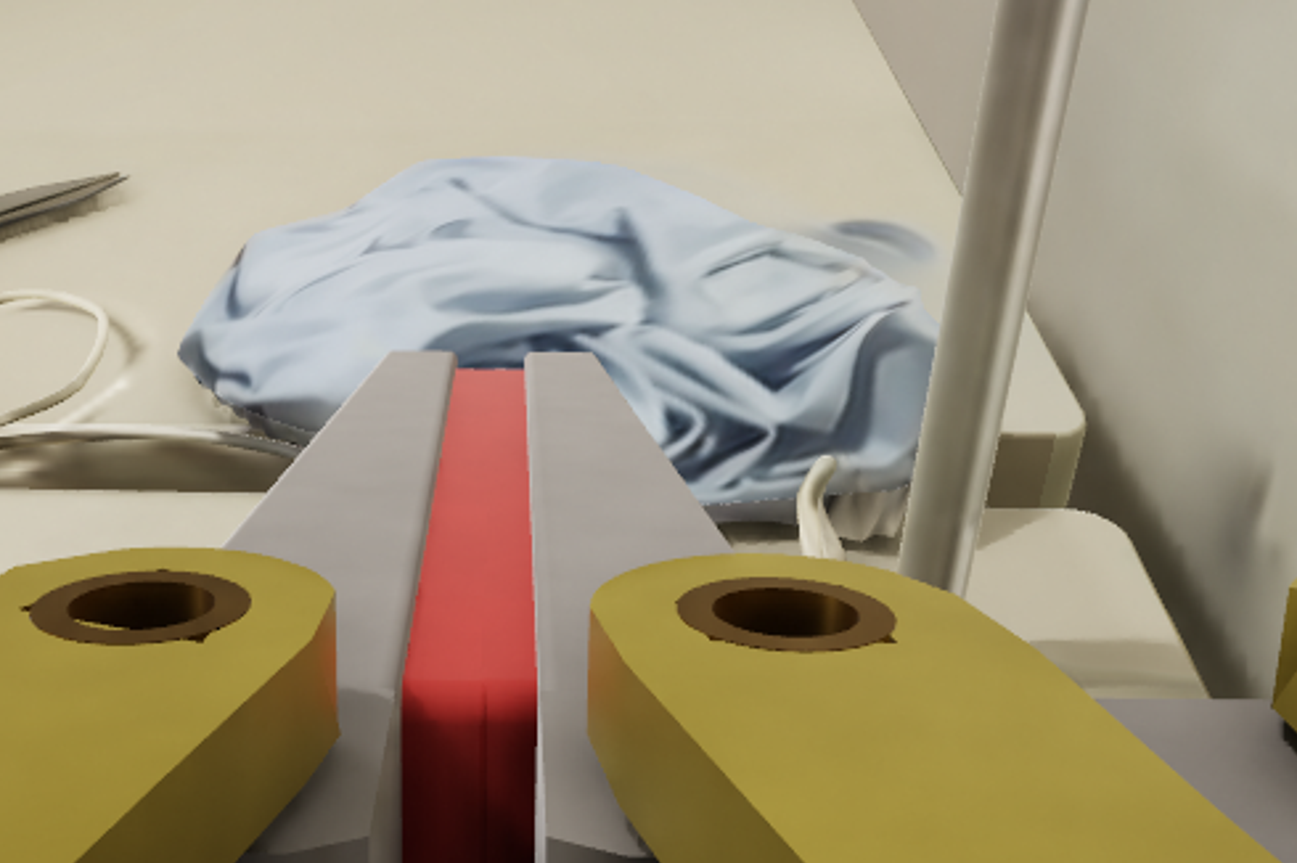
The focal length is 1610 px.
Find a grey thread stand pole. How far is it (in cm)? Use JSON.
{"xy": [1017, 189], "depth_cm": 32.8}
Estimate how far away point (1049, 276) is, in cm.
94.4
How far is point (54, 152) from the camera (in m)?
0.684
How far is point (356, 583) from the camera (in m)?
0.061
